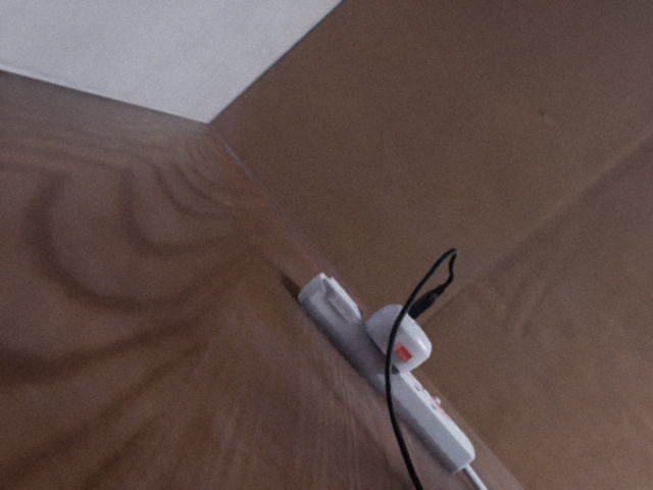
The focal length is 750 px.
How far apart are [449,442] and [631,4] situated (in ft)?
2.331

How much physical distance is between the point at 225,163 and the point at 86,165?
1.680 ft

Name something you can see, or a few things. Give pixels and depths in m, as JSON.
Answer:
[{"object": "white socket", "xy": [441, 427], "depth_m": 0.628}, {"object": "black plug", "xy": [425, 302], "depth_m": 0.630}, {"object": "black cable", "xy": [446, 285], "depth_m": 0.631}]

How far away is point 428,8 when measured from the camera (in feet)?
3.379

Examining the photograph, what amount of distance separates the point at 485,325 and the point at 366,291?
0.178 meters

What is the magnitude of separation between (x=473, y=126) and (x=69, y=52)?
72.3 cm

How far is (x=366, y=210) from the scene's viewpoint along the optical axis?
106.2 centimetres

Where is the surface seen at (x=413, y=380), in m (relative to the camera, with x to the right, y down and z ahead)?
(0.075, 0.116, 0.646)

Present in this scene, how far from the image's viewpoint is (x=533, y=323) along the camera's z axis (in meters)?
1.081

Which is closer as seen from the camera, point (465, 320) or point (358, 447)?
point (358, 447)

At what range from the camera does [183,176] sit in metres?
0.586

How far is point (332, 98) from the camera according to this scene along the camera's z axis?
3.425ft

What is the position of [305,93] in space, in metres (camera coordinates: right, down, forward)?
(-0.029, -0.211, 1.043)

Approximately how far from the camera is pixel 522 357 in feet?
3.568

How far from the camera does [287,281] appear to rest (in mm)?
646

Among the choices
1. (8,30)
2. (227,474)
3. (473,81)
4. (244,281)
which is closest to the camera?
(227,474)

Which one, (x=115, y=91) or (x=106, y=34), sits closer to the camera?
(x=106, y=34)

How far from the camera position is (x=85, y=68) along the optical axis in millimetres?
461
